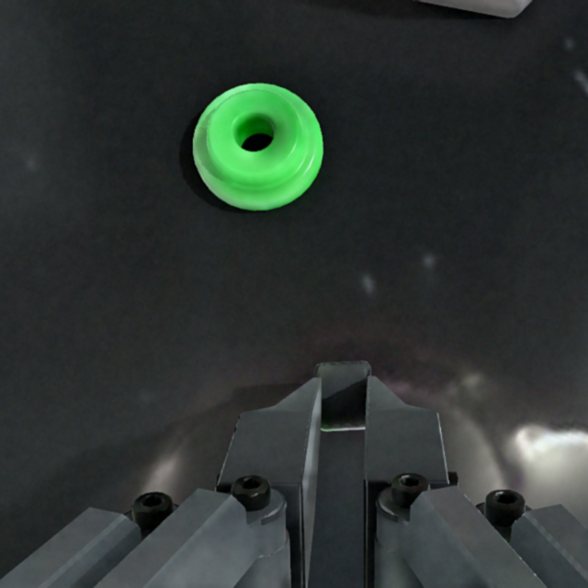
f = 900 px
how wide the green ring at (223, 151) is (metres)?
roughly 0.033 metres
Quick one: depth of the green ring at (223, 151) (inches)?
The depth is 8.6 inches.
